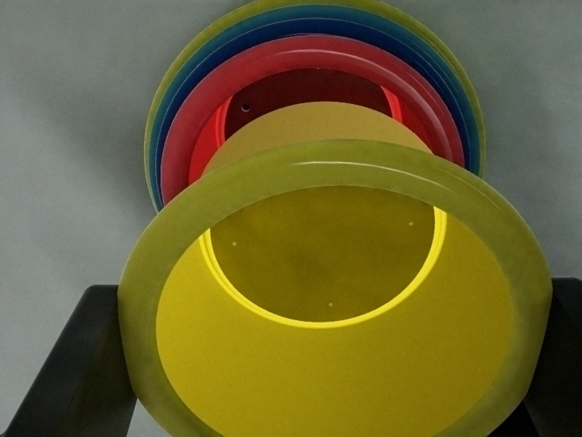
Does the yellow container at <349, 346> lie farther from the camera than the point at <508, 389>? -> Yes
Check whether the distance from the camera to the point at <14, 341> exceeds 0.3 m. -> No
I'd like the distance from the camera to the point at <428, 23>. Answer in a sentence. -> It's about 0.174 m away.
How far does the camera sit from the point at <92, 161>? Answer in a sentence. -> The camera is 0.196 m from the point at <92, 161>.
